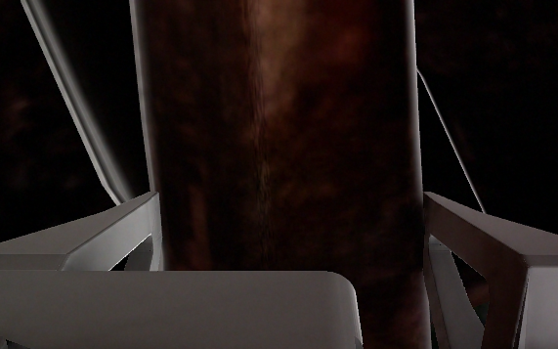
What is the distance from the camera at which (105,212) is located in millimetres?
165

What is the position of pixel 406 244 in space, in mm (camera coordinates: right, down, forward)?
(35, 19, 191)

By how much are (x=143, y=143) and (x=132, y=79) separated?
0.020 metres

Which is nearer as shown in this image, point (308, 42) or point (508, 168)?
point (308, 42)

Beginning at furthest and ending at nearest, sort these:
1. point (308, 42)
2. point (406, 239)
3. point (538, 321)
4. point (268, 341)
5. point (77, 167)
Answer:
point (77, 167)
point (406, 239)
point (308, 42)
point (538, 321)
point (268, 341)

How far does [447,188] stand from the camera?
0.836ft

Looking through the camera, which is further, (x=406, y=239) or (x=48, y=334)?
(x=406, y=239)

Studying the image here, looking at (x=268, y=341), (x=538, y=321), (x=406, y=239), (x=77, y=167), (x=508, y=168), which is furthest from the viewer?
(x=77, y=167)

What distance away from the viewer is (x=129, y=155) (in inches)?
8.60

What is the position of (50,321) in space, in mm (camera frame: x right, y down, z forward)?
(-37, 24, 114)

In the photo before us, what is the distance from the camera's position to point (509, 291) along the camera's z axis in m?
0.130

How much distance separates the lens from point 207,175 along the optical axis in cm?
17.9

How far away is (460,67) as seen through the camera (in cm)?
21.1

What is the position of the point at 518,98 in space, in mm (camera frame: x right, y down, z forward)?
(71, -23, 205)

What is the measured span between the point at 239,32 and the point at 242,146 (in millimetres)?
28

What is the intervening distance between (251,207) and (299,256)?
0.020 m

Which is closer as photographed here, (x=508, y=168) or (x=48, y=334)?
(x=48, y=334)

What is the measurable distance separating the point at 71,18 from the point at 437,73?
0.113 meters

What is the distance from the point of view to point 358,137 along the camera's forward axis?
17.8 cm

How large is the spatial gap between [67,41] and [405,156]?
107mm

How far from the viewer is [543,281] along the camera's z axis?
0.401ft

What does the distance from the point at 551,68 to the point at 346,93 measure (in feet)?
0.224

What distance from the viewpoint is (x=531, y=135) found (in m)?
0.209
